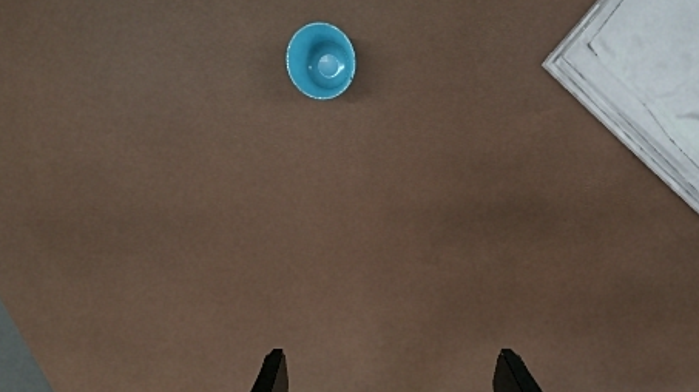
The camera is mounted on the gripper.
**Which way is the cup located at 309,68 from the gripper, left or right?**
Left, judging by the image.

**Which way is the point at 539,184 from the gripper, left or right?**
Right, judging by the image.

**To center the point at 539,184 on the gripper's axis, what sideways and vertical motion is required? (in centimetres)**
Move the gripper 25.0 cm right and 3.1 cm down.

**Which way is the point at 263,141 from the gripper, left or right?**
Left, judging by the image.

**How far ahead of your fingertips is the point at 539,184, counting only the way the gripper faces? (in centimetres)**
About 35.9 cm.

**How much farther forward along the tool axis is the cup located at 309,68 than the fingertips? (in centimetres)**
The cup located at 309,68 is 35.6 cm ahead.

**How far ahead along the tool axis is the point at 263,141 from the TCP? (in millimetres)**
362 mm ahead.

